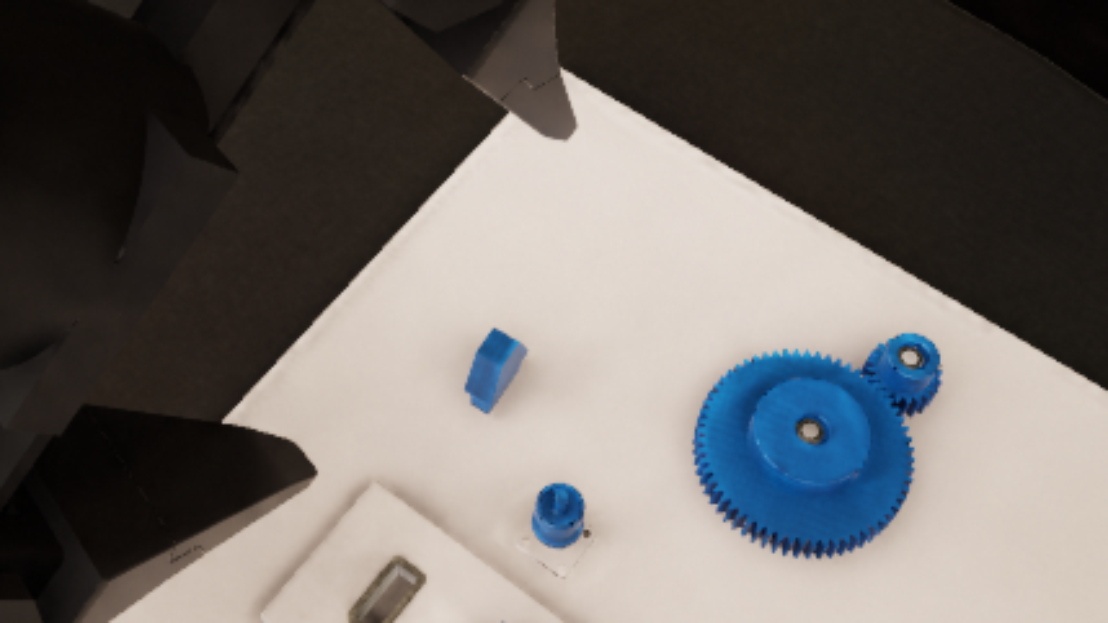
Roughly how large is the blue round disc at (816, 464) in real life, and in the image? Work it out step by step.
Physical size ≈ 6.2 cm
Edges: (713, 386), (890, 520)
Size in the image = √((890 − 713)² + (520 − 386)²) = 222 px
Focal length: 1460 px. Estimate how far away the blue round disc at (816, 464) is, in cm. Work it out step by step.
Distance = focal length × physical size ÷ size in the image = 1460 × 6.2 ÷ 222 = 40.8 cm
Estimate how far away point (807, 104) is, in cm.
50.8
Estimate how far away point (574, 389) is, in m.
0.445
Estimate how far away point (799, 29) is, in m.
0.523
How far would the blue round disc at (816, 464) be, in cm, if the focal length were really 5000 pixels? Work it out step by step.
Distance = focal length × physical size ÷ size in the image = 5000 × 6.2 ÷ 222 = 139.6 cm
